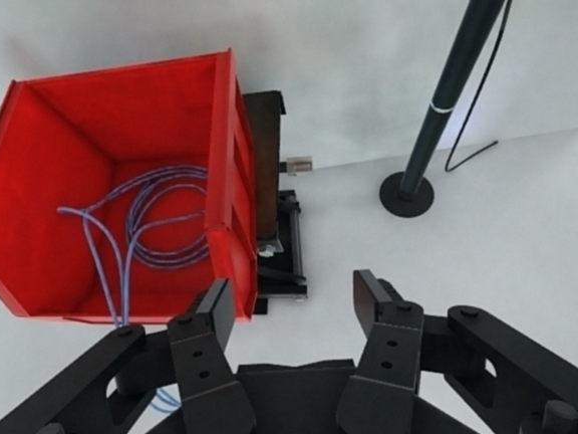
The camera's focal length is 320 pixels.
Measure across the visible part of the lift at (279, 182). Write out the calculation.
Physical span ≈ 34.9 cm
Opposite edges: (275, 90), (286, 298)
Span in pixels = √((286 - 275)² + (298 - 90)²) = 208 px
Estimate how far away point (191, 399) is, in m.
0.063
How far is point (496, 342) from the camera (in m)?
0.086
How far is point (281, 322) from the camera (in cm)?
61.9
